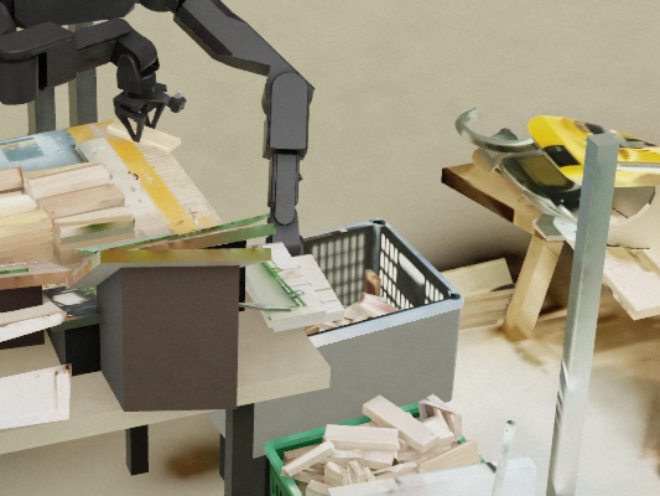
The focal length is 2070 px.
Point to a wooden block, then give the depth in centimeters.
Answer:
(16, 221), 380.6 centimeters

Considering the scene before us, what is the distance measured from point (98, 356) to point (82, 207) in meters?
0.394

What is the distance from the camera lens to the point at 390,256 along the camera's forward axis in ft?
14.636

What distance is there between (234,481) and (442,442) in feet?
1.807

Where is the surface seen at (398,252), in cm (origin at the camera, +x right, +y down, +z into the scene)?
(14.6, 0.9, 442.7)

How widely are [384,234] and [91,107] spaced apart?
0.709 m

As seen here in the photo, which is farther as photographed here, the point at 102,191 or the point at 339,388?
the point at 339,388

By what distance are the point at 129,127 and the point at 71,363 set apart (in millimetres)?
737

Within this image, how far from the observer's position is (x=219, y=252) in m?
3.317

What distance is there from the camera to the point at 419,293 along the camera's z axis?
172.51 inches

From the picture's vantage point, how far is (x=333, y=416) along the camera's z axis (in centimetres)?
425.5

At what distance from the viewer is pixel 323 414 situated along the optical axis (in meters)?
4.239

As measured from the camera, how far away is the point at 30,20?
13.917 ft

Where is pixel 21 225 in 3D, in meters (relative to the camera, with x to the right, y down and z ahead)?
(-0.565, -0.042, 3.797)

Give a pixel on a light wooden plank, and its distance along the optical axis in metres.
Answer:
(151, 137), 4.175 metres

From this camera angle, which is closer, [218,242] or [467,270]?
[218,242]

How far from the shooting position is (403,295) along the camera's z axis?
14.596ft

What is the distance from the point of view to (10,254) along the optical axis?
3.818 meters

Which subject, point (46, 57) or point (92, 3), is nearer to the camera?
point (46, 57)
